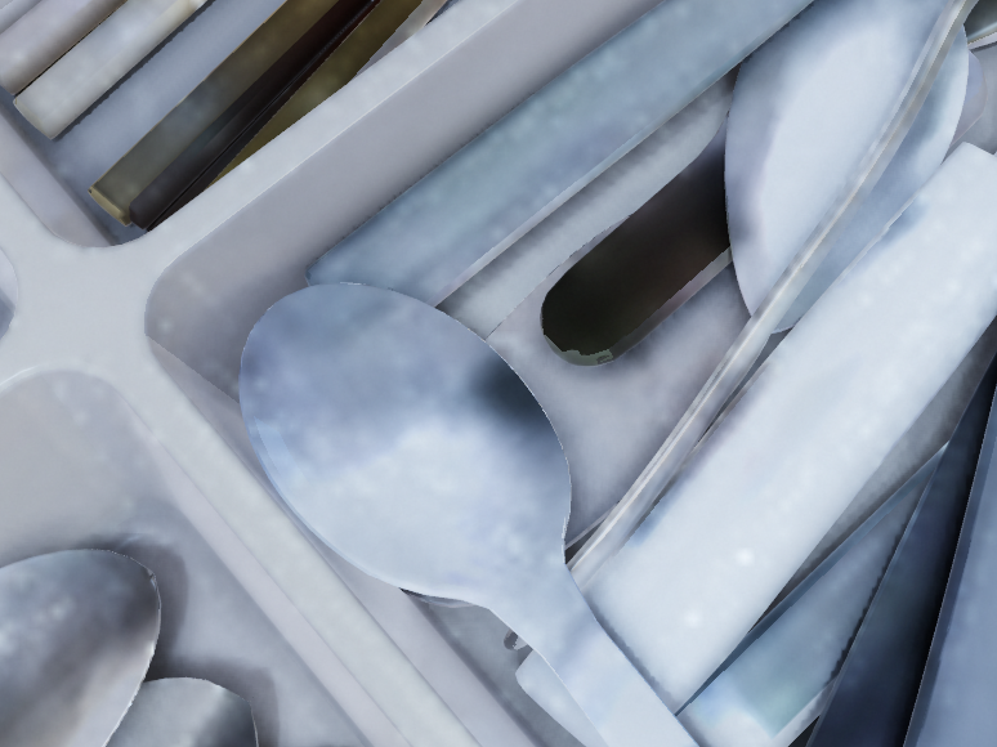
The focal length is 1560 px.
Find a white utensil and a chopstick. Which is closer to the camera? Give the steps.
White utensil: at (764, 468), depth ≈ 20.4 cm
Chopstick: at (76, 80), depth ≈ 23.8 cm
Depths: 20.4 < 23.8
Answer: white utensil
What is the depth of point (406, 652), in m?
0.180
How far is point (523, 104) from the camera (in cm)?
21.6
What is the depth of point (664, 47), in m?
0.219
